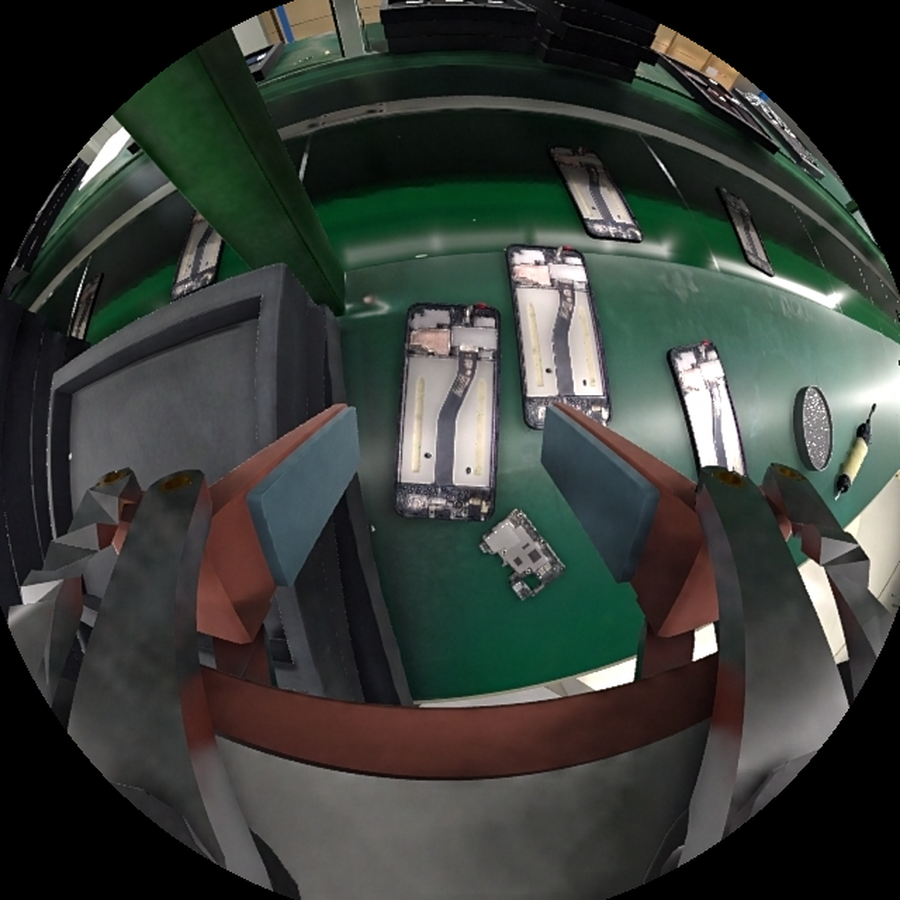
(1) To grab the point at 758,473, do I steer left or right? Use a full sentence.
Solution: The side of the gripper that the point at 758,473 is on is the right.
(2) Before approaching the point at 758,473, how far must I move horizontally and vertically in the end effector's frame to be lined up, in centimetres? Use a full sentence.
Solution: The sideways and vertical offset from the gripper's axis to the point at 758,473 is 34 centimetres right and 8 centimetres down.
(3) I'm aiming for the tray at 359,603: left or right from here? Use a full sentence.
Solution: To grasp the tray at 359,603, the jaws have to slide left.
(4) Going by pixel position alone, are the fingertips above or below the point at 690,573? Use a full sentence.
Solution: The fingertips appear above the point at 690,573 in the image.
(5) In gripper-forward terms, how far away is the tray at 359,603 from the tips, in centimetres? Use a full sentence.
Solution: The forward distance from the fingertips along the approach axis to the tray at 359,603 is 5 centimetres.
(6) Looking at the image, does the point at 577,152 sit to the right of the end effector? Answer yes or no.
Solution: Yes
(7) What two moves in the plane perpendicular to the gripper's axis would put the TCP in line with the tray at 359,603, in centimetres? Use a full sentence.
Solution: The sideways and vertical offset from the gripper's axis to the tray at 359,603 is 6 centimetres left and 14 centimetres down.
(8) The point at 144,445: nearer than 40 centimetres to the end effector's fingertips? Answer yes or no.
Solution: Yes
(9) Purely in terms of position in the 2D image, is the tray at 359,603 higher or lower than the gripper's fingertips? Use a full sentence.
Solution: The tray at 359,603 is lower in the 2D image.
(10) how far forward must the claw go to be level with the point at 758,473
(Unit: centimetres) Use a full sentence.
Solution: The along-axis distance from the fingertips to the point at 758,473 works out to 12 centimetres.
